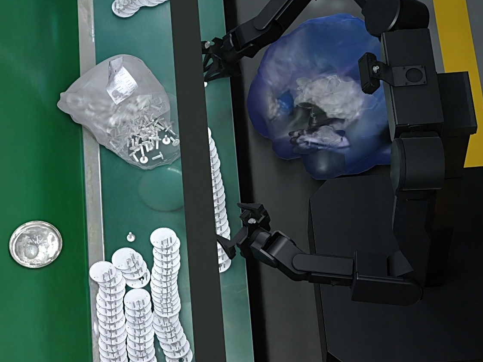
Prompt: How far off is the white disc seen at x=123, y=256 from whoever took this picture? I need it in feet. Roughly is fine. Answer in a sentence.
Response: Relative to the camera, the white disc seen at x=123, y=256 sits at a depth of 14 ft.

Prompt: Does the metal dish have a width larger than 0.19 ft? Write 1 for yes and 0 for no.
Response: 1

